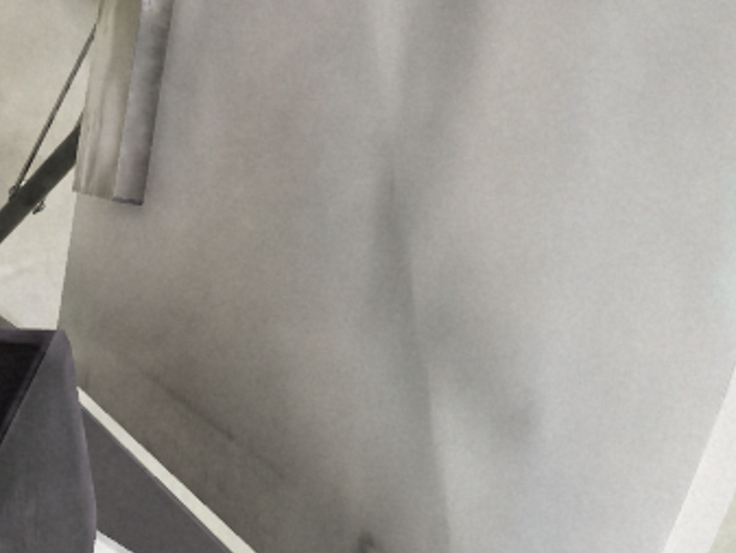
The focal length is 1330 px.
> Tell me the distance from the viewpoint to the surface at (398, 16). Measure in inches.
12.9in from the camera.
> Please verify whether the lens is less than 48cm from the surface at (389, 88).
yes
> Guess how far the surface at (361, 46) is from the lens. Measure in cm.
Approximately 34.6cm.
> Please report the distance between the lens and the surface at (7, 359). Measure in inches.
It's 3.8in away.
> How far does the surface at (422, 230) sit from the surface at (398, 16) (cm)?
Best guess: 6.0cm.
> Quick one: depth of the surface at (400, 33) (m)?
The surface at (400, 33) sits about 0.324m away.
